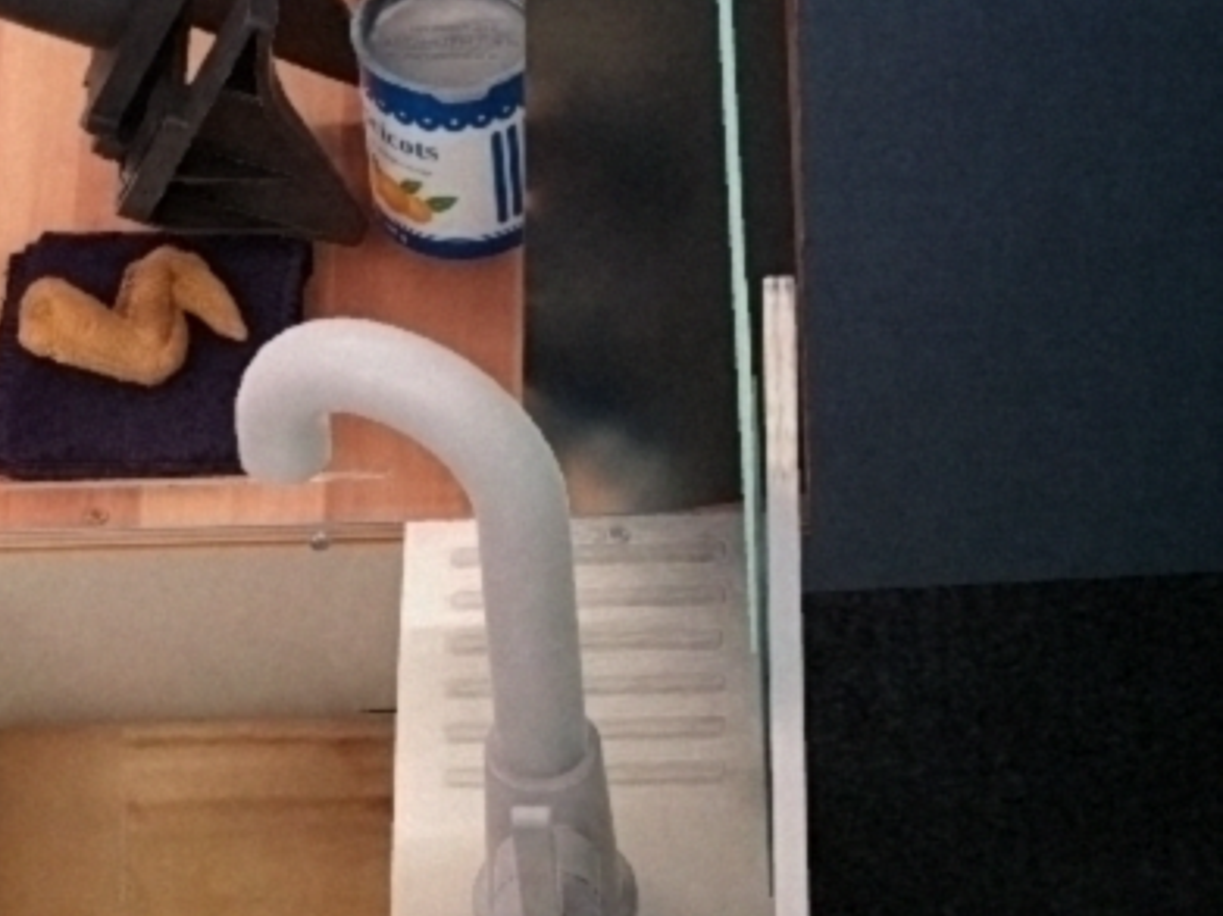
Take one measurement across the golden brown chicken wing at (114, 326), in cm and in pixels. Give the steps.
Actual size ≈ 7.0 cm
Edge pixels: (28, 350), (231, 295)
Size in pixels = √((231 - 28)² + (350 - 295)²) = 210 px
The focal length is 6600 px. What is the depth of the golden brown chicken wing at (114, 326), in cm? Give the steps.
Distance from the camera = focal length · actual size / size in pixels = 6600 · 7.0 / 210 = 220.0 cm
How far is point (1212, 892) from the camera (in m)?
2.619
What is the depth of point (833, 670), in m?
2.725
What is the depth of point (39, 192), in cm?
222.1
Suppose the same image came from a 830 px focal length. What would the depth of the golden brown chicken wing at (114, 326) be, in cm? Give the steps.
Distance from the camera = focal length · actual size / size in pixels = 830 · 7.0 / 210 = 27.7 cm
